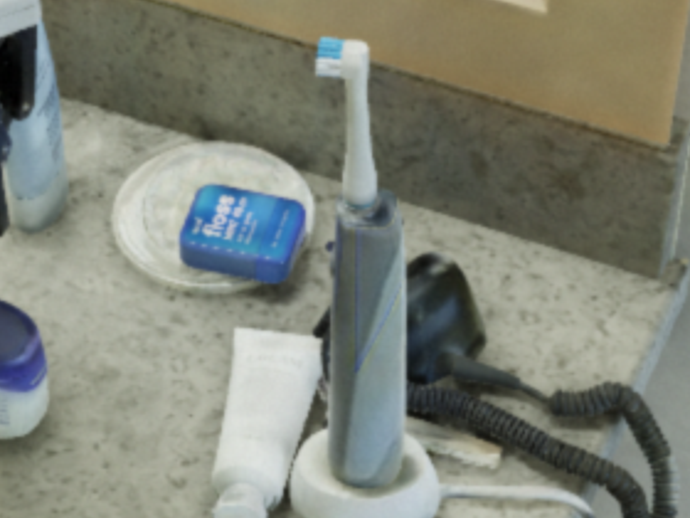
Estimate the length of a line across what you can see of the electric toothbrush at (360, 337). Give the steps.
Actual span ≈ 2.9 cm
Edges: (330, 337), (406, 338)
Apparent span = √((406 - 330)² + (338 - 337)²) = 76 px
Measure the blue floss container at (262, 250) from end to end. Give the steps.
Actual span ≈ 5.3 cm
Edges: (184, 222), (300, 245)
Apparent span = √((300 - 184)² + (245 - 222)²) = 118 px
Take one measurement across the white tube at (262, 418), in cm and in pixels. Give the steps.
Actual span ≈ 3.4 cm
Edges: (224, 412), (302, 425)
Apparent span = √((302 - 224)² + (425 - 412)²) = 79 px
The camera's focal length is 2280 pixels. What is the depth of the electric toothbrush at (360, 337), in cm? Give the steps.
Depth = focal length × actual span / apparent span = 2280 × 2.9 / 76 = 87.0 cm
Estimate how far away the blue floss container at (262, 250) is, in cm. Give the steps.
Depth = focal length × actual span / apparent span = 2280 × 5.3 / 118 = 102.4 cm
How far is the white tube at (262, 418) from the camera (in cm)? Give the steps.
Depth = focal length × actual span / apparent span = 2280 × 3.4 / 79 = 98.1 cm
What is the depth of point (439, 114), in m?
1.01
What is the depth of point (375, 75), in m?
1.01
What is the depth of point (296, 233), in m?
1.02
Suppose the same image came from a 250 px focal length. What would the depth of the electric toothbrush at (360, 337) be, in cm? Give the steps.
Depth = focal length × actual span / apparent span = 250 × 2.9 / 76 = 9.5 cm
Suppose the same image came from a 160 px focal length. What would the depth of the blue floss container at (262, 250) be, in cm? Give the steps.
Depth = focal length × actual span / apparent span = 160 × 5.3 / 118 = 7.2 cm
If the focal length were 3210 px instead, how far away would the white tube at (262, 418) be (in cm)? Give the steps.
Depth = focal length × actual span / apparent span = 3210 × 3.4 / 79 = 138.2 cm
